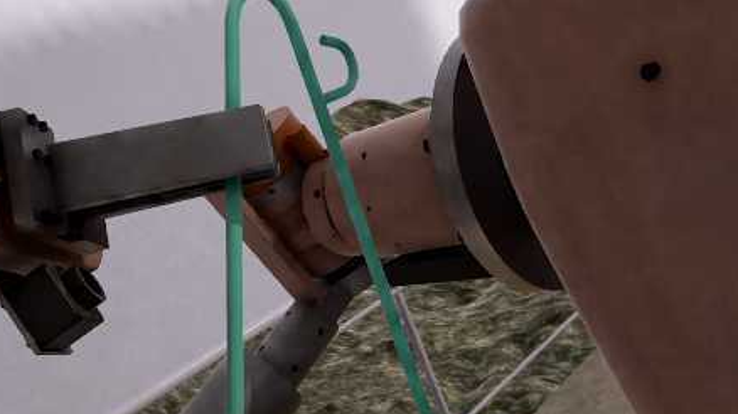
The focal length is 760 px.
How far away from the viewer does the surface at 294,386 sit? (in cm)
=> Roughly 54.1 centimeters.
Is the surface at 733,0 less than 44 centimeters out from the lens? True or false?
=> true
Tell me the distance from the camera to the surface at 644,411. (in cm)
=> The depth is 36.1 centimeters.
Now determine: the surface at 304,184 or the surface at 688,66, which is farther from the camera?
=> The surface at 304,184, it's more distant.
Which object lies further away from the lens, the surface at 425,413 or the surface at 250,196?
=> That would be the surface at 250,196.
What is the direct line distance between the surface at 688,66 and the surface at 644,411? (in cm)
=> Roughly 17.1 centimeters.
